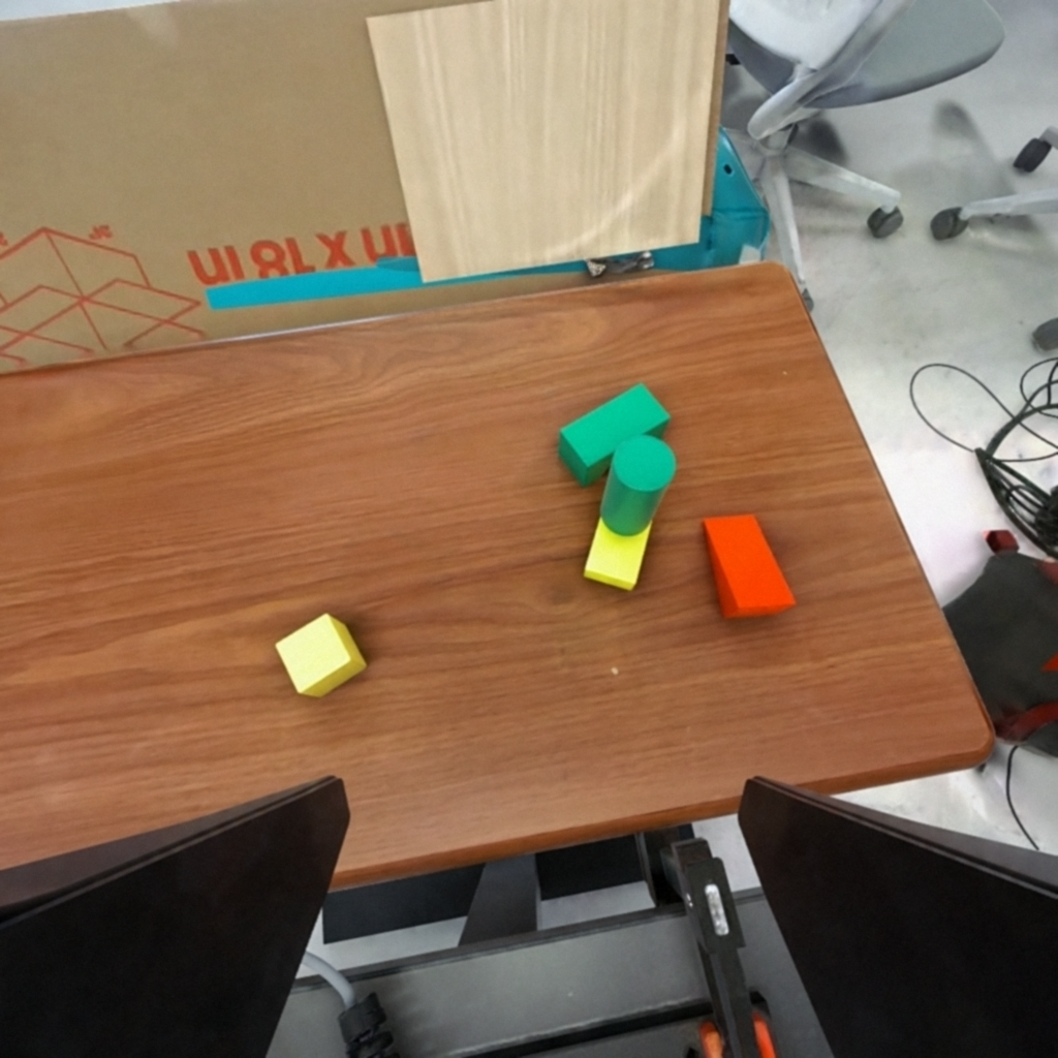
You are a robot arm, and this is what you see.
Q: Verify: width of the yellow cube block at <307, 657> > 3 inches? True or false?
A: False
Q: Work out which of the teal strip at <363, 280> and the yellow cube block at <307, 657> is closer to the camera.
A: The yellow cube block
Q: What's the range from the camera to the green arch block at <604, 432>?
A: Roughly 12.7 inches
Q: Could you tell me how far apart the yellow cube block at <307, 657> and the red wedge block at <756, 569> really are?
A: Roughly 9.5 inches
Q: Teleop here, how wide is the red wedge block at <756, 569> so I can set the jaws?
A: Roughly 1.3 inches
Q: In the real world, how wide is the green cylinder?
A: Roughly 1.2 inches
